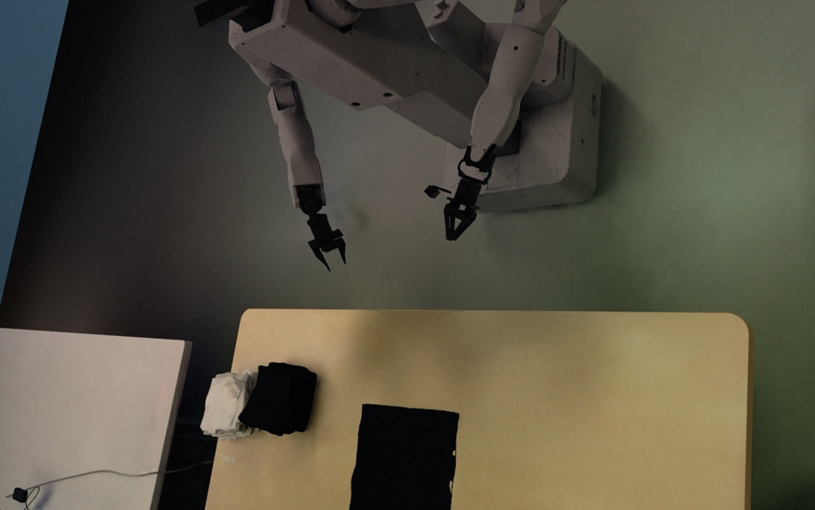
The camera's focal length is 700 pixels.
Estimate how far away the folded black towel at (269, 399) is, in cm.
186.3
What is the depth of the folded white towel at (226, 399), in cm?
197.7
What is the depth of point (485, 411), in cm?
158.9
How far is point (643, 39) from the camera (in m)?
2.420
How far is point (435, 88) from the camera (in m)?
1.962
